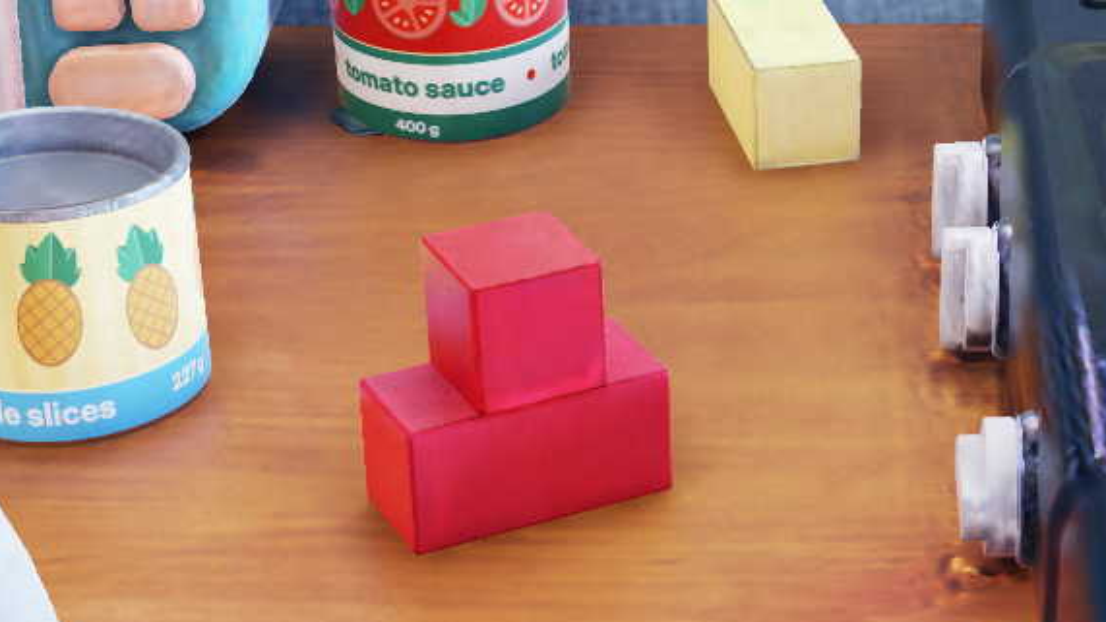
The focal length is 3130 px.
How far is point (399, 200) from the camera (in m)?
0.819
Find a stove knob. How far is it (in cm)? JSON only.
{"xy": [981, 458], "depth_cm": 64.5}
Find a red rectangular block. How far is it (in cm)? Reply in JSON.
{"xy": [595, 462], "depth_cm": 67.1}
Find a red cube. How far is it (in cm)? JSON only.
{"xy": [527, 301], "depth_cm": 64.5}
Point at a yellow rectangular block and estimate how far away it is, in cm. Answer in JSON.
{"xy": [777, 103], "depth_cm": 82.0}
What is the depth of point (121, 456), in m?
0.704
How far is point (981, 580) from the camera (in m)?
0.647
